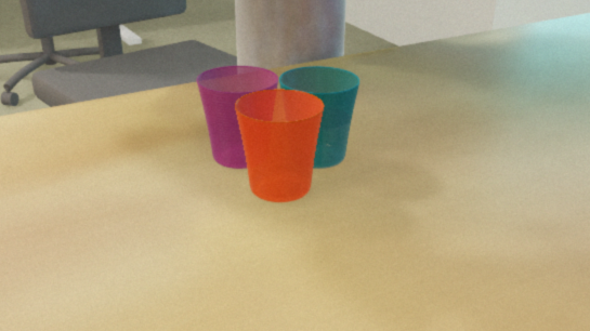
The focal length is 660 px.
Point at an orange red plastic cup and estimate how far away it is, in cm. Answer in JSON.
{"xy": [289, 136], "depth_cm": 53.0}
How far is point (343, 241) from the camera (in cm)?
52.2
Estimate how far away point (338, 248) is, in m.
0.514
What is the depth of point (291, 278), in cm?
47.8
